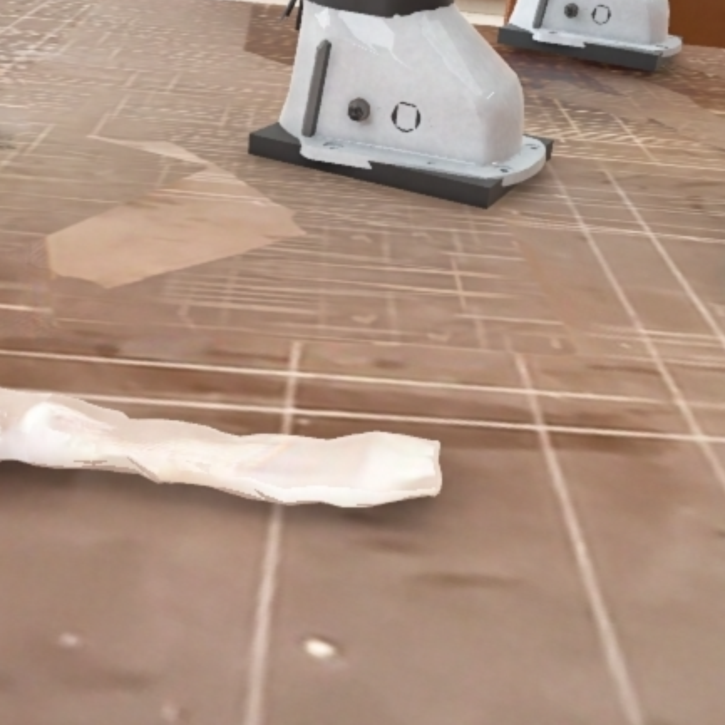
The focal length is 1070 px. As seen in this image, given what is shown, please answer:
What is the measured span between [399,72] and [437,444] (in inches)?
17.37

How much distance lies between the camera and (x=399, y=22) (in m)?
0.809

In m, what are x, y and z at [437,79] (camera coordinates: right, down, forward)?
(0.056, -0.211, 0.807)

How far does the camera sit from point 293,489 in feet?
1.374

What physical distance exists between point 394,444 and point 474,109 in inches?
17.13

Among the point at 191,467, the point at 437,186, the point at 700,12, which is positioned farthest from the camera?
the point at 700,12

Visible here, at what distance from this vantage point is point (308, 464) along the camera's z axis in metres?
0.427

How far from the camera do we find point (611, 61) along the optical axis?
1.321m

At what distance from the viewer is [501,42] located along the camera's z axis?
1371mm

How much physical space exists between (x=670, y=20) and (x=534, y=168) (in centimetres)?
119.7

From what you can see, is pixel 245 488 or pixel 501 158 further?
pixel 501 158

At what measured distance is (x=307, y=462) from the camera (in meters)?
0.428

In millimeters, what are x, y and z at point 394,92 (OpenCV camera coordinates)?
(24, -203, 819)

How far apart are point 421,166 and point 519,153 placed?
99 millimetres

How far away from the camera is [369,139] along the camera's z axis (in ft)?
2.754

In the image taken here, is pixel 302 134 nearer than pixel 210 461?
No

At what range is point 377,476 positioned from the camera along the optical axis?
0.423 meters

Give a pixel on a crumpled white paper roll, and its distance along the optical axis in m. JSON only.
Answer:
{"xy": [392, 471], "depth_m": 0.425}
